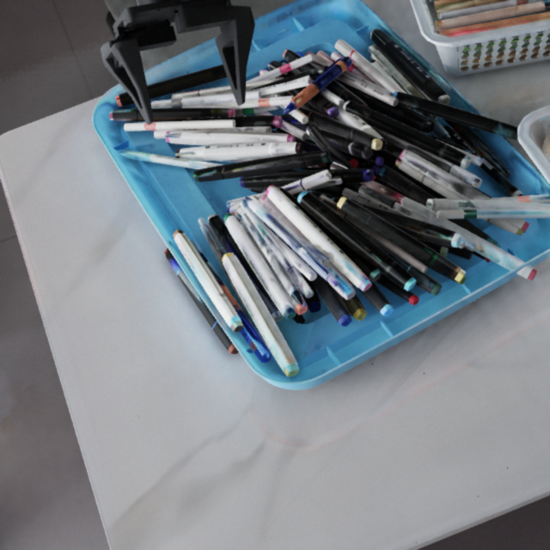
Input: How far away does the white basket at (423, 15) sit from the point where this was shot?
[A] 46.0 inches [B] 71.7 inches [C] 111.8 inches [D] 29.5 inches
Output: [A]
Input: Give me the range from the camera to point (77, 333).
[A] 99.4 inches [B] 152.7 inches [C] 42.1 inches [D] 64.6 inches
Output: [C]
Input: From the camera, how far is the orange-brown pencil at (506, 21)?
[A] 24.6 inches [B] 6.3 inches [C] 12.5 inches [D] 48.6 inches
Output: [D]
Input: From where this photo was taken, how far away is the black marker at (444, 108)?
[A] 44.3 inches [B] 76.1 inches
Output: [A]
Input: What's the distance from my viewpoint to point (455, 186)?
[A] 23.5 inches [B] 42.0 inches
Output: [B]
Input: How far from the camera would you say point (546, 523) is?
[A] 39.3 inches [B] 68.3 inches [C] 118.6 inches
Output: [A]
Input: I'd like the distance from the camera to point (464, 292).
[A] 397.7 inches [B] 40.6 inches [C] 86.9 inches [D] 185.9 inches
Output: [B]
